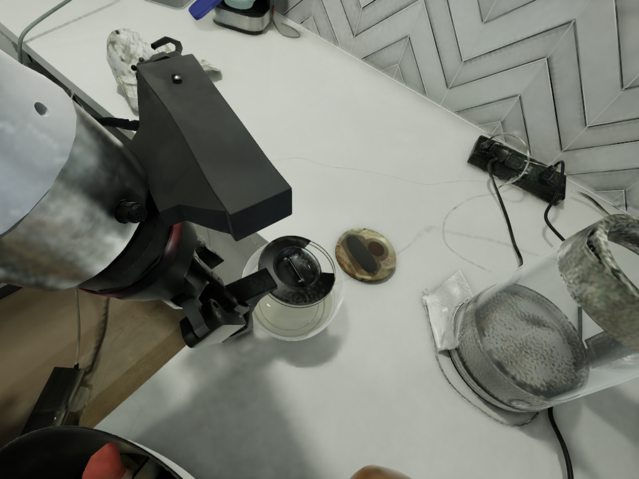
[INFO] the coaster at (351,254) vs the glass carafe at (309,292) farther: coaster
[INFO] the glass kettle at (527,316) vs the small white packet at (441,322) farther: small white packet
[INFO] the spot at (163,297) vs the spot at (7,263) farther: spot at (163,297)
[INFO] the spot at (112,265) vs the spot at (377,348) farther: spot at (377,348)
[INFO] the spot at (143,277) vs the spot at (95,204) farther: spot at (143,277)
